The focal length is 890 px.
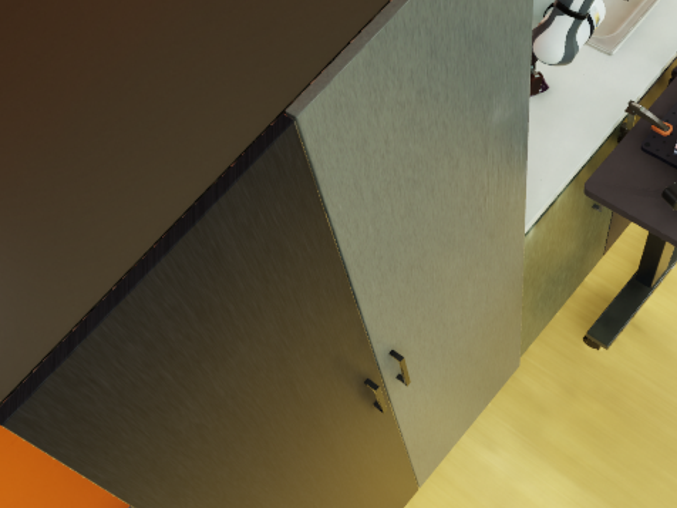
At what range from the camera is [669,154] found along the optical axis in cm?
201.5

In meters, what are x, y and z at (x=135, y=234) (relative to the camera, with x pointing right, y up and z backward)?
(-0.225, 0.022, -0.981)

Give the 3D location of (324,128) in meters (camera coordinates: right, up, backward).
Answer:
(-0.017, 0.149, -1.079)

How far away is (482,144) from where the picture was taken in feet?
4.898

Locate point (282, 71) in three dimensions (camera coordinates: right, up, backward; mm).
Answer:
(-67, 213, -1056)

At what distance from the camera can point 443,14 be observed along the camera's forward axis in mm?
1155

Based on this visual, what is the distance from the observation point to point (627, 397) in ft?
8.695

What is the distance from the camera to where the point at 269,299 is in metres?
1.203

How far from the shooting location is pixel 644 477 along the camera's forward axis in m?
2.536

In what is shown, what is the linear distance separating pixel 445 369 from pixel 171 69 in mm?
1172

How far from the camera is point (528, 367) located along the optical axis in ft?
8.991

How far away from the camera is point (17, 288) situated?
3.192 feet

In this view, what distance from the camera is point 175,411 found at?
1.166m
